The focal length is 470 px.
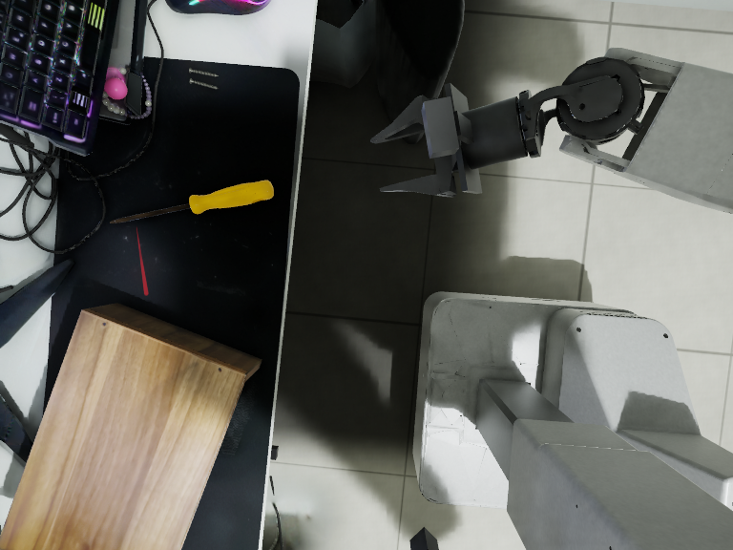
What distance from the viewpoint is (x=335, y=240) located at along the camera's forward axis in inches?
53.22

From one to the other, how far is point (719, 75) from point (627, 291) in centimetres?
111.7

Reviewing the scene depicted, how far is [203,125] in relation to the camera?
0.607 meters

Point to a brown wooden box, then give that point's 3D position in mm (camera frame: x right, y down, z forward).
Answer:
(107, 408), at (-305, 156, 547)

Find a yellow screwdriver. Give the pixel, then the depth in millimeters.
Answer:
(245,190), 584 millimeters

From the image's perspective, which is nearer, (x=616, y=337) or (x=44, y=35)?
(x=44, y=35)

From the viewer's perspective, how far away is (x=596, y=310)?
1086 millimetres

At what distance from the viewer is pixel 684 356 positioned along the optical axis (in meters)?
1.343

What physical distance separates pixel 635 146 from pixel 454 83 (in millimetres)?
983

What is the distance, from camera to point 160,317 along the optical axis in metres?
0.619

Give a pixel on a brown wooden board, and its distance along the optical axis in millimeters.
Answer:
(175, 337), 571 millimeters

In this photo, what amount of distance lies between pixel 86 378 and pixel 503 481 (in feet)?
3.105

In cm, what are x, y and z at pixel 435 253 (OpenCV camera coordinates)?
(20.0, -6.2, 134.7)

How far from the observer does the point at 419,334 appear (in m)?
1.358

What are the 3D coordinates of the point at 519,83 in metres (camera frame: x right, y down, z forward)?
(0.435, -0.543, 1.322)

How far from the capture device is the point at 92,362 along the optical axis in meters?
0.545

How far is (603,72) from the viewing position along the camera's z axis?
385mm

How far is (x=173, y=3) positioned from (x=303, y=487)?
1.260 meters

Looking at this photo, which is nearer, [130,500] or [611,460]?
[130,500]

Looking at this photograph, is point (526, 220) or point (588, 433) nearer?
point (588, 433)
